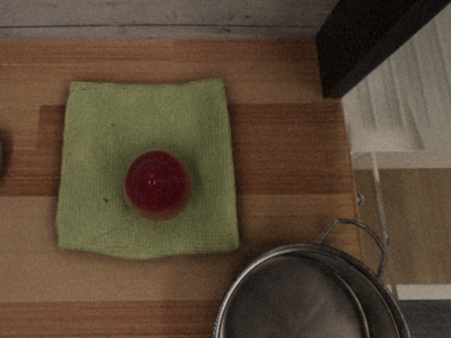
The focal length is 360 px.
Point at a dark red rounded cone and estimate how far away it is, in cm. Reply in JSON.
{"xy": [164, 199], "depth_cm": 18.2}
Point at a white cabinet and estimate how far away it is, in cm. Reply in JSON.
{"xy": [445, 290], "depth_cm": 31.9}
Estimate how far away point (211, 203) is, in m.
0.212
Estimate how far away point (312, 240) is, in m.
0.217
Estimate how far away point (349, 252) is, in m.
0.215
